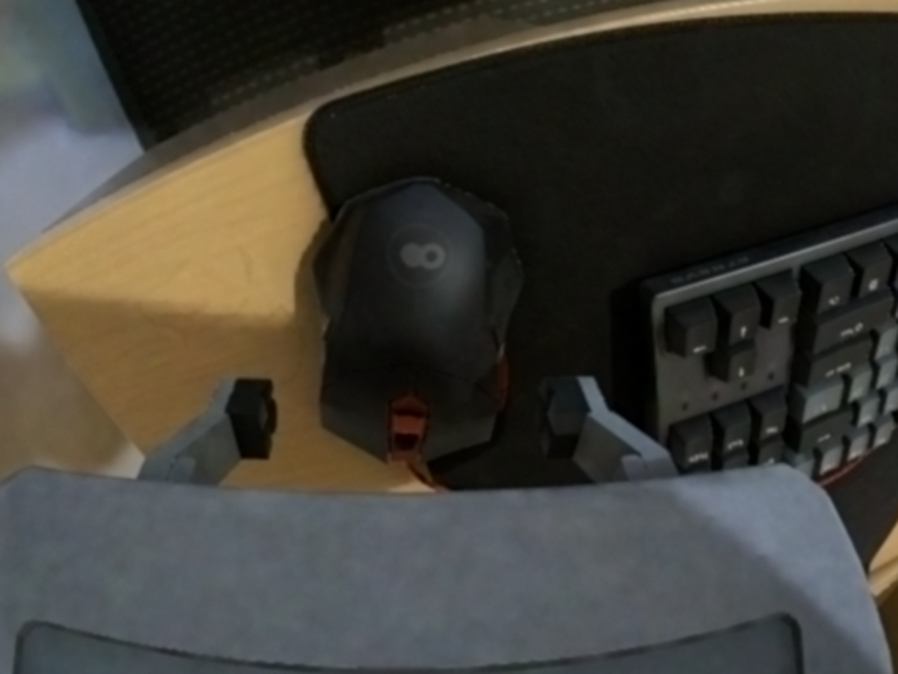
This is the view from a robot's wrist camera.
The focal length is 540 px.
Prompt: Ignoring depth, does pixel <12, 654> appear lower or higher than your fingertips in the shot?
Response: lower

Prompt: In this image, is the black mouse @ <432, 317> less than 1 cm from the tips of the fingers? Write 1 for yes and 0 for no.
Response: 0

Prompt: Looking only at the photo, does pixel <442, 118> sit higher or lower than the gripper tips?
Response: higher

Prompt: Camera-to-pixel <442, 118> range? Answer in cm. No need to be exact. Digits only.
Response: 16

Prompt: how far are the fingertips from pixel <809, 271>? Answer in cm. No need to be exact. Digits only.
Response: 16

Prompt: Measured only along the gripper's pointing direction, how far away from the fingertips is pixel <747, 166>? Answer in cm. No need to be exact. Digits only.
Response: 5

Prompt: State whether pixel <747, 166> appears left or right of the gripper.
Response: right

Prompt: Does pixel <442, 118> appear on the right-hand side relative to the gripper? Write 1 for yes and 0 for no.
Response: 1

